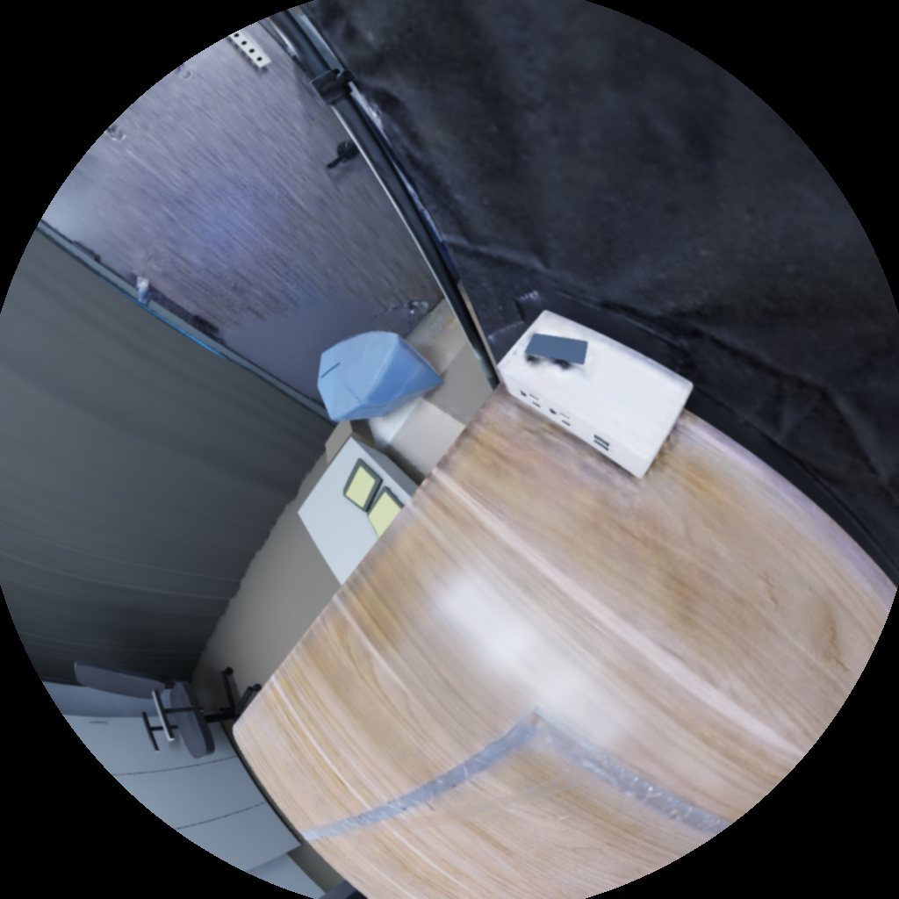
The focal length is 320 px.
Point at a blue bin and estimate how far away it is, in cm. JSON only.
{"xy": [370, 385], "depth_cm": 106.5}
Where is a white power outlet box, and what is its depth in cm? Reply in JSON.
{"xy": [643, 411], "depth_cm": 18.9}
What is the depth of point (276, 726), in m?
0.27
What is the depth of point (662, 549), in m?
0.19
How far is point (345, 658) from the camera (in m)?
0.27
